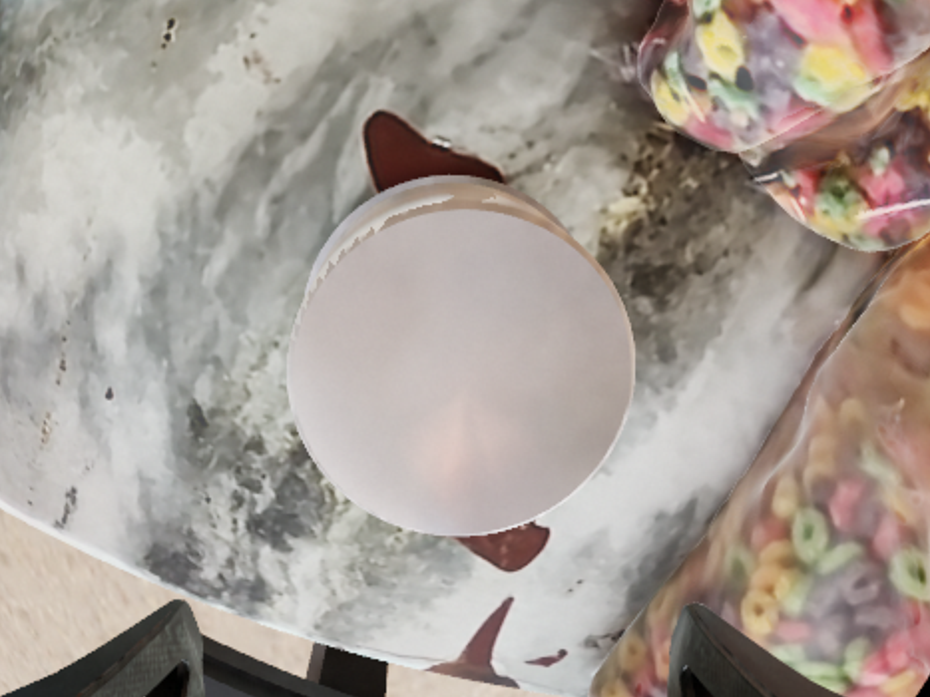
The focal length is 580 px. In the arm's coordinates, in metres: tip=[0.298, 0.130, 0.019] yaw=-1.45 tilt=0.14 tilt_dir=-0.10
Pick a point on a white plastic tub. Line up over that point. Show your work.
White plastic tub: at (427, 323)
Where the gripper would land: (428, 512)
Offset right in the image: about 0.000 m
Offset up in the image: about 0.051 m
Image right, in the arm's axes = (cos(yaw), sin(yaw)) = (cos(-1.45), sin(-1.45)) = (0.121, -0.993)
Image up, in the arm's axes = (-sin(yaw), cos(yaw)) = (0.993, 0.121)
Move = offset right * image right + offset up * image up = 0.000 * (0.121, -0.993) + 0.051 * (0.993, 0.121) = (0.051, 0.006) m
Target = tip + move = (0.298, 0.130) + (0.051, 0.006) = (0.349, 0.136) m
Distance to move = sqrt(0.051^2 + 0.006^2) = 0.051 m
Lined up already (within 0.02 m)? 0.051 >= 0.02, so no
